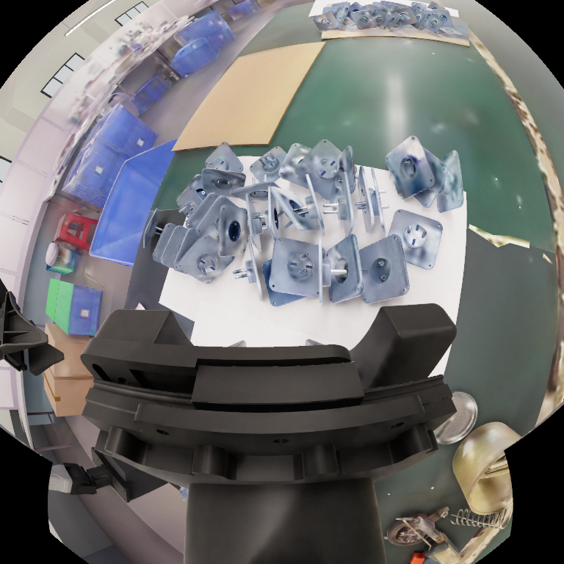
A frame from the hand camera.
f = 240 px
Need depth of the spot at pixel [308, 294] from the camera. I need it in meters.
~0.275 meters
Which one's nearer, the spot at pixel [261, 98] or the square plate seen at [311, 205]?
the square plate seen at [311, 205]
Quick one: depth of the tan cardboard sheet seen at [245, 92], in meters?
~0.434 meters
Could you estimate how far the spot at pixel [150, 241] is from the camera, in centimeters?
~43.9 centimeters
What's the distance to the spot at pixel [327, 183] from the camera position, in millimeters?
~289 millimeters
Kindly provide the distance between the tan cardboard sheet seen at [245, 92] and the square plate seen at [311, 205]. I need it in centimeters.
~43.3 centimeters
